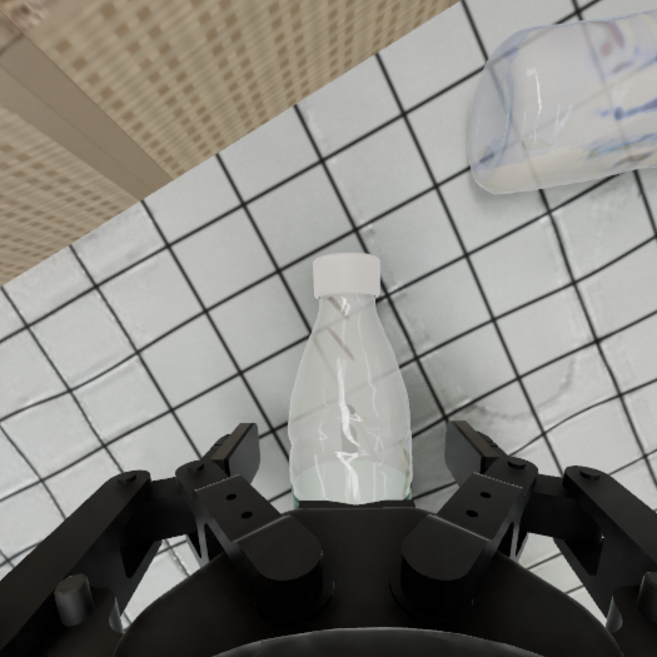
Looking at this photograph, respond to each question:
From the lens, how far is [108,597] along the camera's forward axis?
59 millimetres

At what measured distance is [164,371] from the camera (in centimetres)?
19.3

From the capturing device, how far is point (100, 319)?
196mm

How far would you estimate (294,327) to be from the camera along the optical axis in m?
0.190

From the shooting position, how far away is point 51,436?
195 mm

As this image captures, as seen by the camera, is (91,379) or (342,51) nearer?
(91,379)

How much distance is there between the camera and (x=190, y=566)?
0.613 feet

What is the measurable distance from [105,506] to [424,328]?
0.162 meters

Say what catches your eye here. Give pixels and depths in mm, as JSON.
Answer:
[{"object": "clear bottle", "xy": [341, 433], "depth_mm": 127}]

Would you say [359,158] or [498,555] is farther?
[359,158]

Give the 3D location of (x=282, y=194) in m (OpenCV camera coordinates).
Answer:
(-0.024, -0.068, 0.194)

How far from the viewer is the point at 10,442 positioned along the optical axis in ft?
0.643

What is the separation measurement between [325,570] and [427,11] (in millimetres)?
705

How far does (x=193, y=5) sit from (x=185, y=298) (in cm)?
32.2

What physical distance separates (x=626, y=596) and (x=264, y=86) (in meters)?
0.579

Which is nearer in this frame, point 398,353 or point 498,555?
point 498,555

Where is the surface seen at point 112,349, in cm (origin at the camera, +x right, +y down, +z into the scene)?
(-12.6, 1.7, 19.5)

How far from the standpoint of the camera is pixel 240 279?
0.634ft
